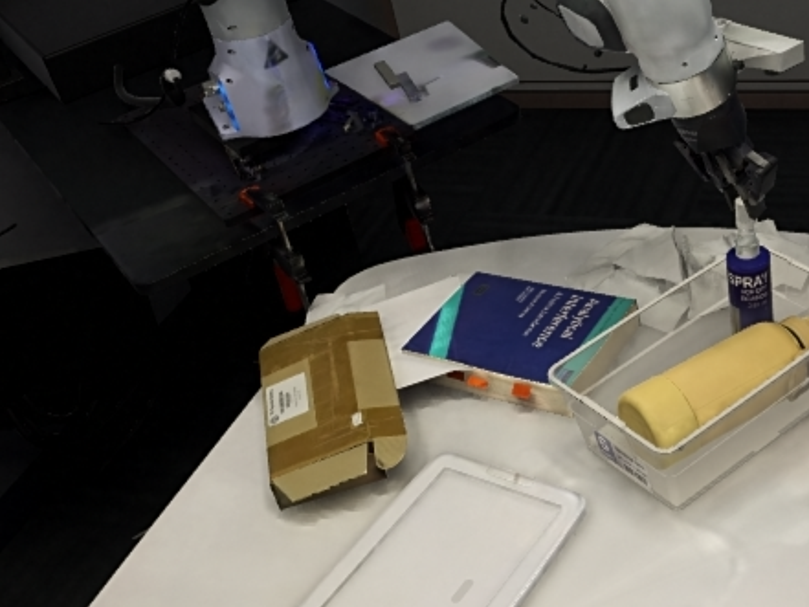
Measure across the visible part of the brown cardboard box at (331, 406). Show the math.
Actual size ≈ 15.9 cm
Opposite edges: (264, 422), (396, 392)
Size in the image = √((396 - 264)² + (422 - 392)²) = 135 px
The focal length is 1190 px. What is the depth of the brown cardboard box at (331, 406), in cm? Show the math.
Distance = focal length · actual size / size in the image = 1190 · 15.9 / 135 = 140.2 cm
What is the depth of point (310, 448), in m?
1.344
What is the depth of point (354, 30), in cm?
207.9
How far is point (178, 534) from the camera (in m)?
1.342
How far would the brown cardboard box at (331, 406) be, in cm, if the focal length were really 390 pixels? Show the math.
Distance = focal length · actual size / size in the image = 390 · 15.9 / 135 = 45.9 cm
